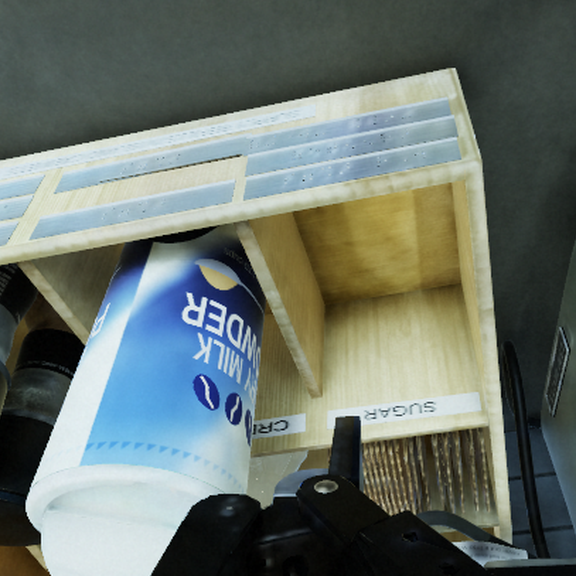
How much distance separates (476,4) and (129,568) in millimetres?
275

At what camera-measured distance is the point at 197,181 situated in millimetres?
267

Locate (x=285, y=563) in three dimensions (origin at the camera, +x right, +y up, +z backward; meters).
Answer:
(-0.001, -0.057, -0.115)

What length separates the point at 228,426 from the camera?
0.757 ft

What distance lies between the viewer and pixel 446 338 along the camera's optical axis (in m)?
0.334

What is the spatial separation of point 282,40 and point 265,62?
13 mm

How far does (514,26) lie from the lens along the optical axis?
0.273 meters

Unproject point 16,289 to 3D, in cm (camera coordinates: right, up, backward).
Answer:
(-13.3, -0.4, -31.9)

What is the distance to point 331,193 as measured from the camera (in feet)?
0.783

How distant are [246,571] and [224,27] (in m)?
0.249

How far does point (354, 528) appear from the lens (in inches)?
3.84

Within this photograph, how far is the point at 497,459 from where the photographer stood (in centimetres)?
29.2

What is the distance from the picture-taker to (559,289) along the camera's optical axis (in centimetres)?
37.4

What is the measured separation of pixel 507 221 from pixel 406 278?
69 mm

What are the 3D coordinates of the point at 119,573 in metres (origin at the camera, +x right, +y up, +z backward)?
(-0.061, -0.106, -0.215)

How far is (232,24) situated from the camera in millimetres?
287
